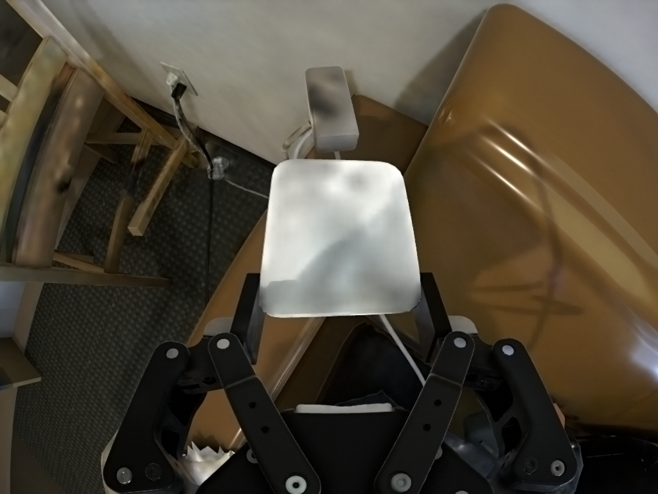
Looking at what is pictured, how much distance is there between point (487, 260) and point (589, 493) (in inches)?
12.18

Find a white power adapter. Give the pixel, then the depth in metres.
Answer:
[316, 241], 0.144 metres

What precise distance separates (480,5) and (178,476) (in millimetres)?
296

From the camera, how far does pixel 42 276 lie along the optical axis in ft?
1.458

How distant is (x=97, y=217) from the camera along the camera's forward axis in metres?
1.034

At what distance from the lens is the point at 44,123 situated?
1.346 feet

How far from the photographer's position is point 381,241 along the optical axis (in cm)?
14.3

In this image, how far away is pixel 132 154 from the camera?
41.72 inches

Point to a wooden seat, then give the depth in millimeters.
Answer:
(61, 118), 423 millimeters

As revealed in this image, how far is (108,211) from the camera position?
1034 mm

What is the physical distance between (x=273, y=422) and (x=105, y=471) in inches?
2.17

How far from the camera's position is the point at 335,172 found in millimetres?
153

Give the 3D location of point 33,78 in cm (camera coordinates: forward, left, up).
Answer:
(31.9, 48.7, 27.8)

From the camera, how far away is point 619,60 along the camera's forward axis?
128 millimetres

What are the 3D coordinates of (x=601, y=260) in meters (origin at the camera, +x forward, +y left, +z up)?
(0.134, -0.150, -0.008)

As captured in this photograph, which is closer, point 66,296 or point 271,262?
point 271,262

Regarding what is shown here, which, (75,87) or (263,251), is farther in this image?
(75,87)

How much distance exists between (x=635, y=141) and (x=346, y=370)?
378 mm

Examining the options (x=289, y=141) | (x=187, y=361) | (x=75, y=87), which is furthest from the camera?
(x=75, y=87)
